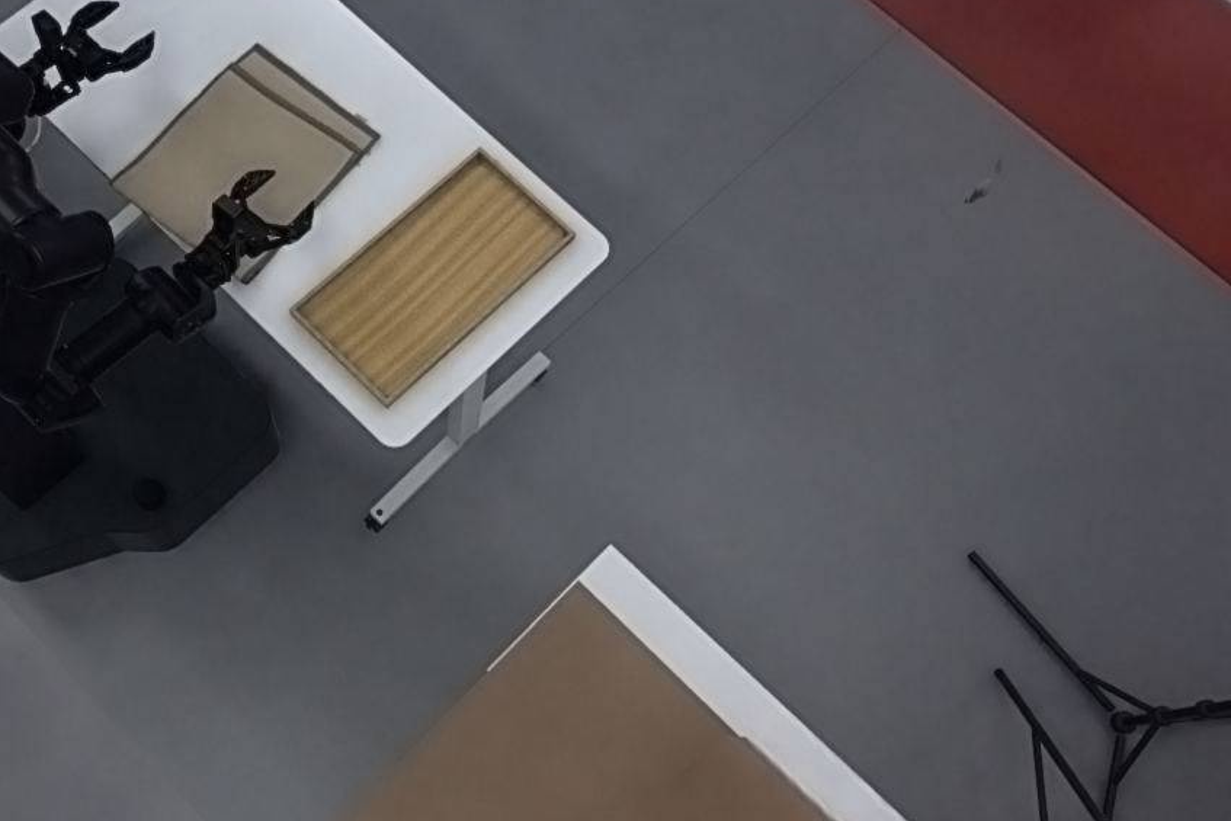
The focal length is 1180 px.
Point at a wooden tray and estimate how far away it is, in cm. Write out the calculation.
Pixel: (474, 266)
Endpoints: (341, 355), (521, 193)
Size in the image = √((521 - 341)² + (355 - 193)²) = 242 px
Actual size ≈ 48.0 cm
Distance from the camera = focal length × actual size / size in the image = 1180 × 48.0 / 242 = 234.0 cm
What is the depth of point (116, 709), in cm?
272.4
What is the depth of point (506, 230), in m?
2.27
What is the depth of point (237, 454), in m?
2.60
